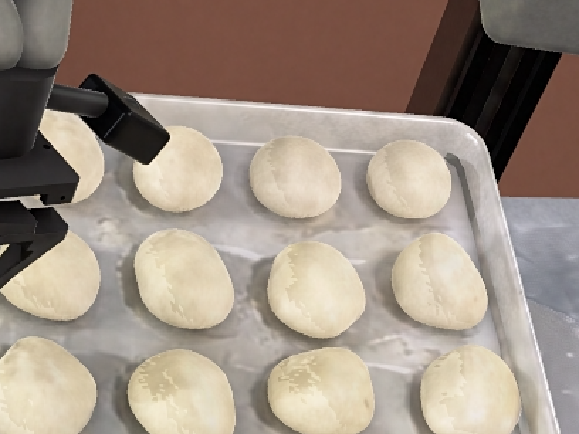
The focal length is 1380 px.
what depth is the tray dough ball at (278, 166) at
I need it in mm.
It's about 939 mm away.
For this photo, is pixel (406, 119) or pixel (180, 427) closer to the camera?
Looks like pixel (180, 427).
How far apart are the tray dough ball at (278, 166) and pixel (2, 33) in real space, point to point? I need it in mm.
About 322 mm.
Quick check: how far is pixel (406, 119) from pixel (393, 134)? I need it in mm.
Just about 14 mm.
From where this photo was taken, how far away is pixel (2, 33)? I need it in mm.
Its depth is about 647 mm.
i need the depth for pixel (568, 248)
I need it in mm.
1039 mm, roughly.
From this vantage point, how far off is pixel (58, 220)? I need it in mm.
707 mm.
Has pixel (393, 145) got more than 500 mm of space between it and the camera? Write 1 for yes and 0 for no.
1
